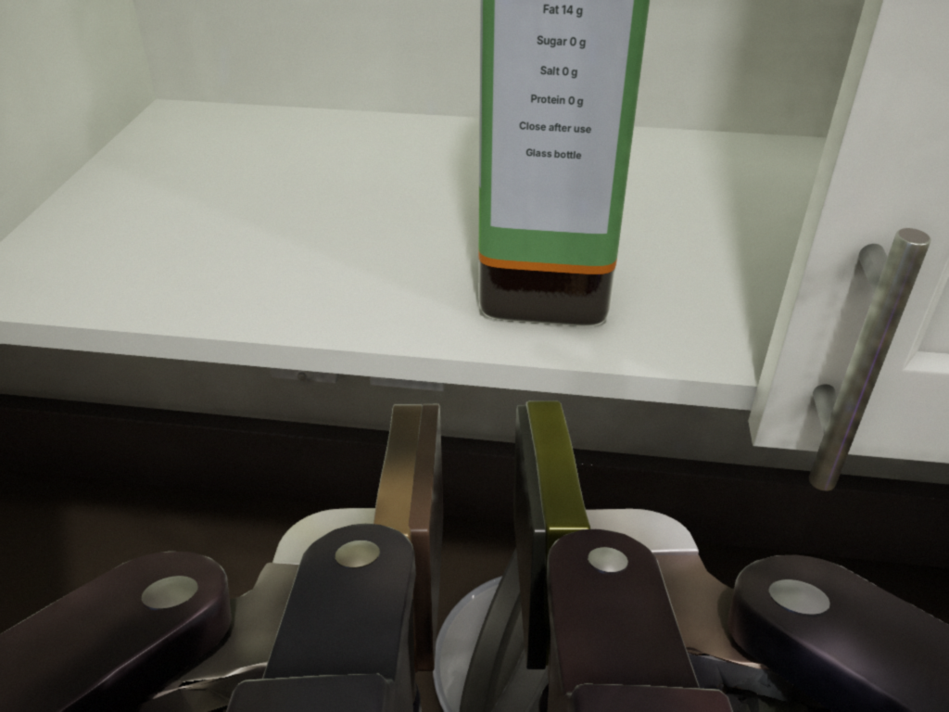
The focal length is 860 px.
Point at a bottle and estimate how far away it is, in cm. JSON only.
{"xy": [532, 247], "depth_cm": 43.2}
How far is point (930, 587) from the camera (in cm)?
89.2
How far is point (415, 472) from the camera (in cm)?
11.1
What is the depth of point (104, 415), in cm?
94.4
